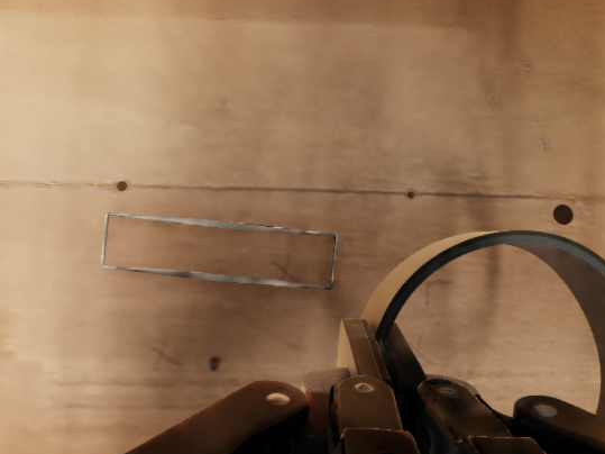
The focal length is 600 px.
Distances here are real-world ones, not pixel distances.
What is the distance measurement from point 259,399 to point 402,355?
4.3cm

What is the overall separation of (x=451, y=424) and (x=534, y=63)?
0.214 metres

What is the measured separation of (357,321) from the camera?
6.45 inches

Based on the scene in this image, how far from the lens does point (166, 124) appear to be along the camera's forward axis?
0.868 feet

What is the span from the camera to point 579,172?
0.276 meters

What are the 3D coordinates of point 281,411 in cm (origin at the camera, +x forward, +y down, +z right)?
(11.3, 3.4, -0.4)

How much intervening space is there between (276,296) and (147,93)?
106 millimetres

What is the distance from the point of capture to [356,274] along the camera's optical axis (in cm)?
26.7

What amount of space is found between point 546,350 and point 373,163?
0.113 m

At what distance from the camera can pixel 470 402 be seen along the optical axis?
0.400ft

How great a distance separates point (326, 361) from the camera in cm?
26.5

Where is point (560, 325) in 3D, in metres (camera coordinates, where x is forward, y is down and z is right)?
(0.272, 0.044, 0.115)

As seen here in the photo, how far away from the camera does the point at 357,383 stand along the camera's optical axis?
0.125 metres

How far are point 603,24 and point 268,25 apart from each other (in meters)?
0.154

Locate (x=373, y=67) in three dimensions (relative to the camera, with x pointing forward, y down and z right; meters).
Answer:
(0.272, -0.072, 0.032)

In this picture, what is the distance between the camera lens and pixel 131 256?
0.261 metres

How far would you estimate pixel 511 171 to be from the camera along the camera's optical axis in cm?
27.4
